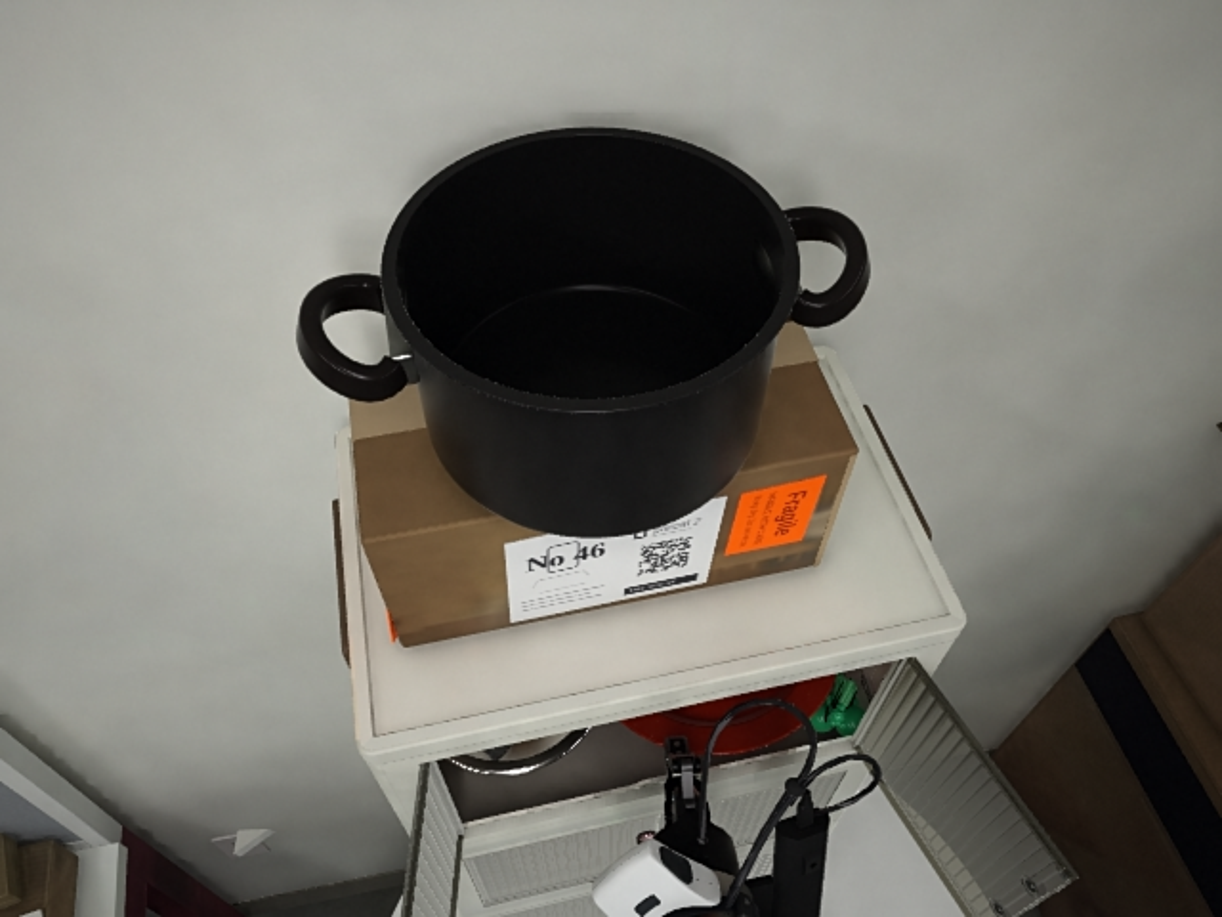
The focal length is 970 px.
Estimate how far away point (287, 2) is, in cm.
59.4
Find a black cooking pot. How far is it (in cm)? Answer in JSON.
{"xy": [577, 388], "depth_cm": 68.0}
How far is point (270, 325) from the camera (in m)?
0.795
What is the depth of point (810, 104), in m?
0.727
